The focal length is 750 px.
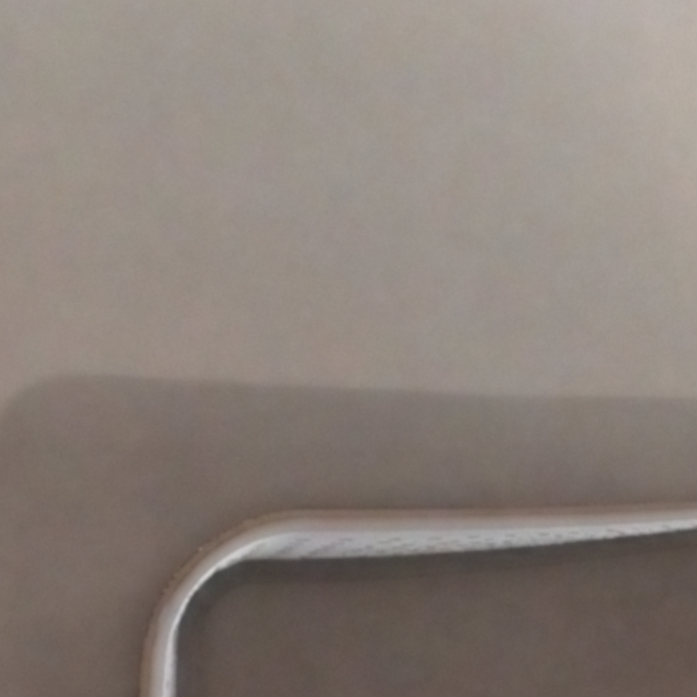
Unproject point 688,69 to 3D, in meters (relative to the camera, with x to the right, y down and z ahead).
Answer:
(0.108, -0.083, 0.204)

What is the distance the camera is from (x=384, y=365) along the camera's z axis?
5.79 inches

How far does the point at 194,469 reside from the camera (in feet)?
0.43

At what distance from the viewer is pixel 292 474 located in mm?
136

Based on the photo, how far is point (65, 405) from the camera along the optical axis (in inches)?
4.99

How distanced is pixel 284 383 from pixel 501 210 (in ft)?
0.21

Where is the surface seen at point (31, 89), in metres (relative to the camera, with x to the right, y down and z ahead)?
(-0.066, -0.056, 0.142)

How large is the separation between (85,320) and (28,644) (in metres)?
0.06

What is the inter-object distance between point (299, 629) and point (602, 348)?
0.297 feet

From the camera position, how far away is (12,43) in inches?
5.65

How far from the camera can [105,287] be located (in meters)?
0.14

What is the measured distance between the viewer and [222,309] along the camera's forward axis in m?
0.14

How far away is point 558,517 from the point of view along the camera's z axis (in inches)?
3.19

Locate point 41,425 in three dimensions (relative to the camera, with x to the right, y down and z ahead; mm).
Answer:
(-54, 14, 125)

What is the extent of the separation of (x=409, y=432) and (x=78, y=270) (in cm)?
7.1

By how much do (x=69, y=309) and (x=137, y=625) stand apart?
0.196 feet

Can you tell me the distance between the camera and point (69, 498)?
123mm

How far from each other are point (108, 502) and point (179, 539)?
1.4 cm
